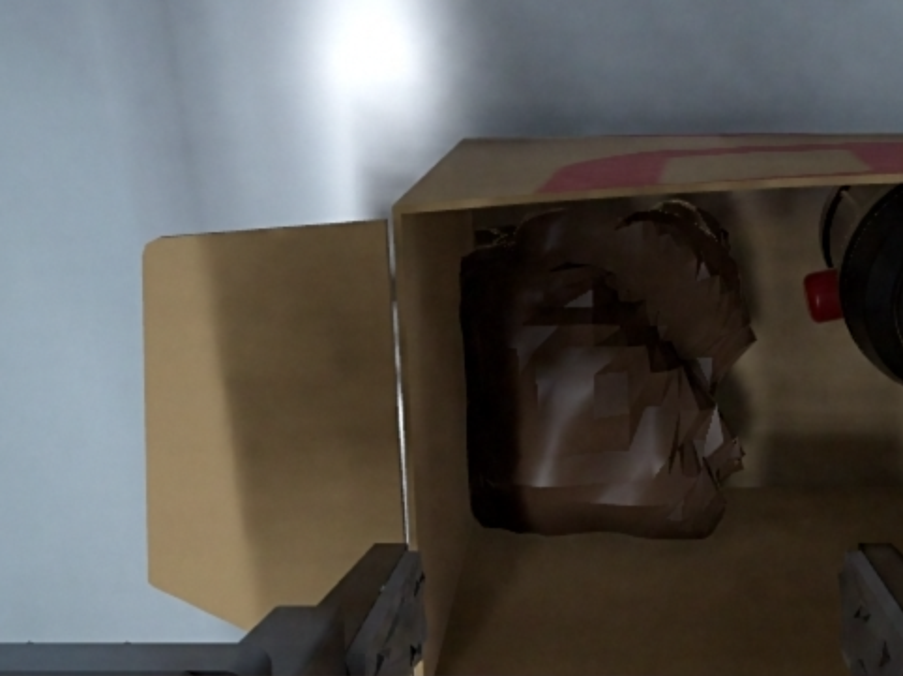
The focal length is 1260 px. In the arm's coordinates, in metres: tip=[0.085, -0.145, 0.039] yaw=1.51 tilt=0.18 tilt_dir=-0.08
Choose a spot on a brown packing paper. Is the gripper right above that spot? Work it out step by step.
Brown packing paper: pixel (594, 298)
Spot straight below the gripper: (629, 411)
Offset right in the image ≈ -0.006 m
Offset up in the image ≈ 0.021 m
Image right, in the arm's axes = (cos(yaw), sin(yaw)) = (cos(1.51), sin(1.51)) = (0.061, 0.998)
Image up, in the arm's axes = (-sin(yaw), cos(yaw)) = (-0.998, 0.061)
Move = offset right * image right + offset up * image up = -0.006 * (0.061, 0.998) + 0.021 * (-0.998, 0.061) = (-0.021, -0.005) m
Target = tip + move = (0.085, -0.145) + (-0.021, -0.005) = (0.064, -0.150) m
Distance to move = sqrt((-0.021)^2 + (-0.005)^2) = 0.022 m
Lined up (within 0.02 m)? 0.022 >= 0.02, so no
